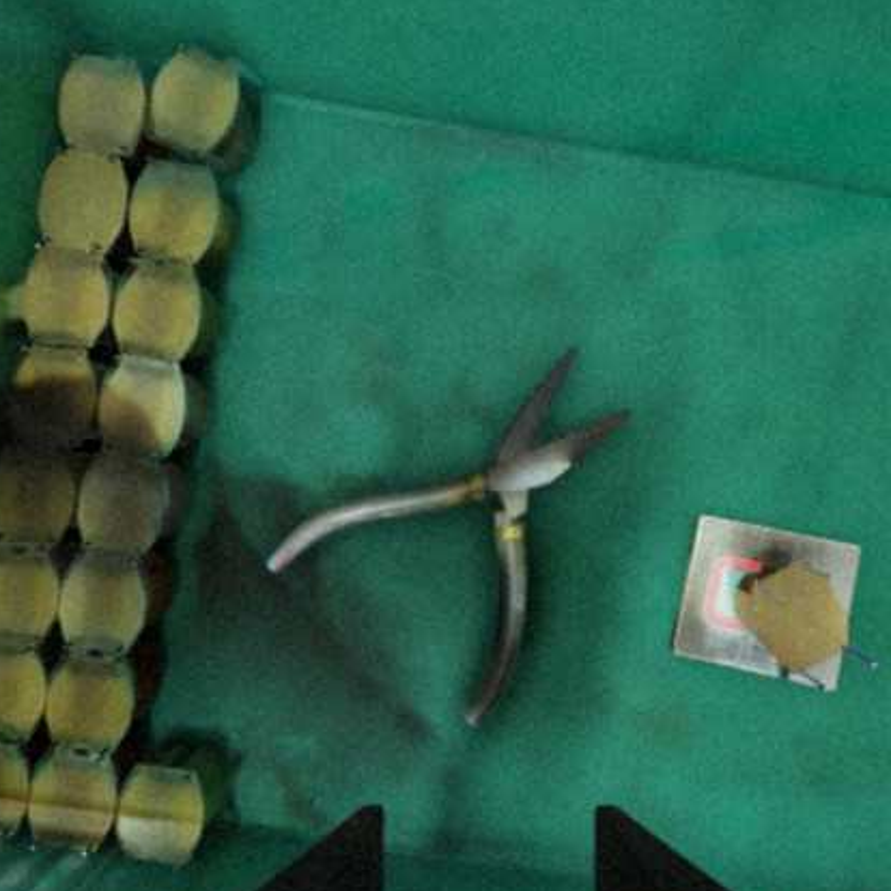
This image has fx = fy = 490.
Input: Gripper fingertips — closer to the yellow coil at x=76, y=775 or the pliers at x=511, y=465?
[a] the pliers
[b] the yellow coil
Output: [a]
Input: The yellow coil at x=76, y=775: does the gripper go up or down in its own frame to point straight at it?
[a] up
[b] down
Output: [b]
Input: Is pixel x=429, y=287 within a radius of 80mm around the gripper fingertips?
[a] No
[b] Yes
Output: [a]
